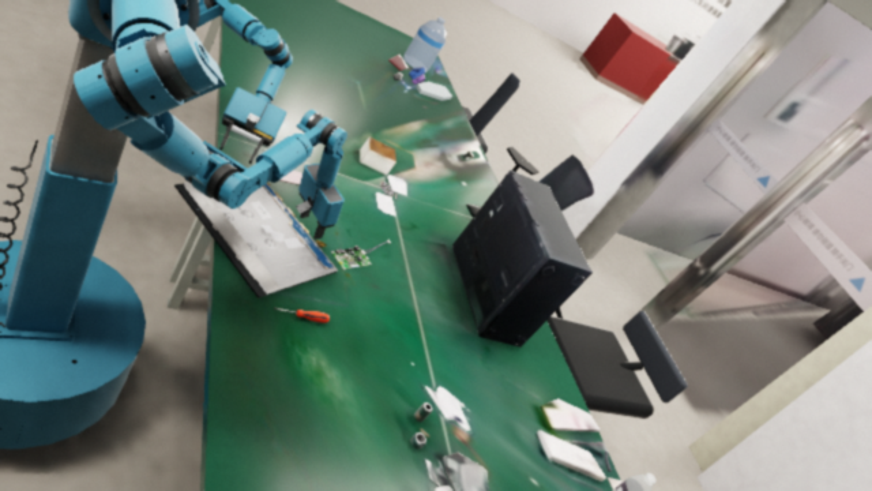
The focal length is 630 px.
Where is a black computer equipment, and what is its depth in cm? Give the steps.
Pixel: (506, 296)
Opposite edges: (470, 306), (561, 211)
Apparent span = sqrt((561 - 470)^2 + (306 - 211)^2) = 132 px
True span ≈ 41.7 cm
Distance = focal length * true span / apparent span = 630 * 41.7 / 132 = 199.0 cm
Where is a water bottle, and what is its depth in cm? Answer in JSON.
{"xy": [431, 47], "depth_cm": 321.2}
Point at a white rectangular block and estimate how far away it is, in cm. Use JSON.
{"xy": [575, 456], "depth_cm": 175.9}
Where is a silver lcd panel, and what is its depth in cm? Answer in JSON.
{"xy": [250, 242], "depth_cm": 169.2}
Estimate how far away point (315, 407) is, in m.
1.438
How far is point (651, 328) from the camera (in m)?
2.837
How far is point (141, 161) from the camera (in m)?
2.815
